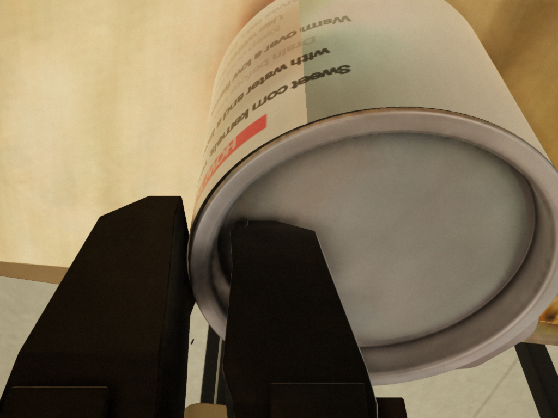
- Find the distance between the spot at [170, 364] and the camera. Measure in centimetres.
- 8.1 centimetres
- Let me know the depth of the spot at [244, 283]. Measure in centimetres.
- 8.5 centimetres
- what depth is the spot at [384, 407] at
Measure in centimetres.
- 7.3 centimetres
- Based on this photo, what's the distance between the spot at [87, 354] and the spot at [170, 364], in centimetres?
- 1.2 centimetres
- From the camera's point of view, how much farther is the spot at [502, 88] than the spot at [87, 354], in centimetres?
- 2.5 centimetres
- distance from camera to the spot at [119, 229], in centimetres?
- 9.0 centimetres
